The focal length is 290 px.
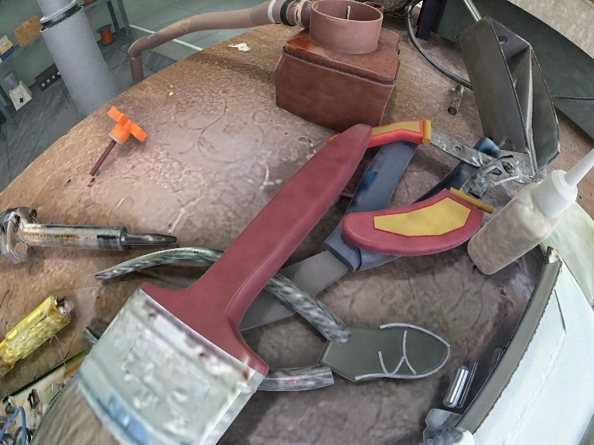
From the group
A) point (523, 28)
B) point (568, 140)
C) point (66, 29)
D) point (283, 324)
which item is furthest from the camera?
point (66, 29)

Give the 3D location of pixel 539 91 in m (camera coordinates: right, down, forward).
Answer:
(0.196, -0.106, 0.159)

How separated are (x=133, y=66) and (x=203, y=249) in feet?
0.912

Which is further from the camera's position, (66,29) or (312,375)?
(66,29)

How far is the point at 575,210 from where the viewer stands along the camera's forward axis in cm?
15.3

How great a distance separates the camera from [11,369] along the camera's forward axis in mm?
96

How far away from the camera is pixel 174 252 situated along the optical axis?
4.77 inches

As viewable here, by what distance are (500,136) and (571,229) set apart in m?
0.087

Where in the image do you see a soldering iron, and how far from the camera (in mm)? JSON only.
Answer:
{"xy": [14, 222], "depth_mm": 110}

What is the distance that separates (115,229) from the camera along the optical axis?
0.428ft

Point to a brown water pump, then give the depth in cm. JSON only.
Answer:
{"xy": [360, 66], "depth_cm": 14.0}

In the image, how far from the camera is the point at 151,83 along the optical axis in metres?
0.217

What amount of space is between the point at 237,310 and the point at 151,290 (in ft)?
0.109

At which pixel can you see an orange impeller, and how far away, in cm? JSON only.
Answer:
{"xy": [123, 124], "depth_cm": 16.0}

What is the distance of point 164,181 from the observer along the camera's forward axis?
16.3 centimetres

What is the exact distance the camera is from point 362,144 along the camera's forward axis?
144mm

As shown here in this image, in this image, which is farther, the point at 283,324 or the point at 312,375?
the point at 283,324

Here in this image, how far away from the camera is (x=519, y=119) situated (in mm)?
145

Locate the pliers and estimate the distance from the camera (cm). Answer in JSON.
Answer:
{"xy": [399, 235], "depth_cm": 11.9}

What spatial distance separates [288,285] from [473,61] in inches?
8.34

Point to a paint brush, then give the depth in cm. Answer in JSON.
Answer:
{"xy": [137, 375], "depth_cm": 7.5}

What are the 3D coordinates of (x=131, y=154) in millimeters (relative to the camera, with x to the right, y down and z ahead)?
(-114, -47, 174)
